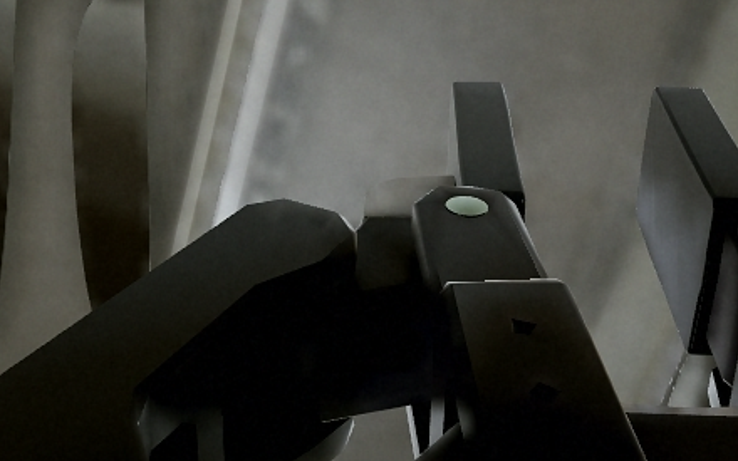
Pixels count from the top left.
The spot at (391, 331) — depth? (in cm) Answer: 12.4 cm
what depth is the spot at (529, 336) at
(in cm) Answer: 9.7 cm
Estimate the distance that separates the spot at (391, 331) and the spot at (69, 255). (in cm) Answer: 22.3 cm
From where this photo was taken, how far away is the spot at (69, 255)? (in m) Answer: 0.330 m
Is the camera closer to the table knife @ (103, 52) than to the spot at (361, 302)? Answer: no
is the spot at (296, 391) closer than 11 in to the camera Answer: yes
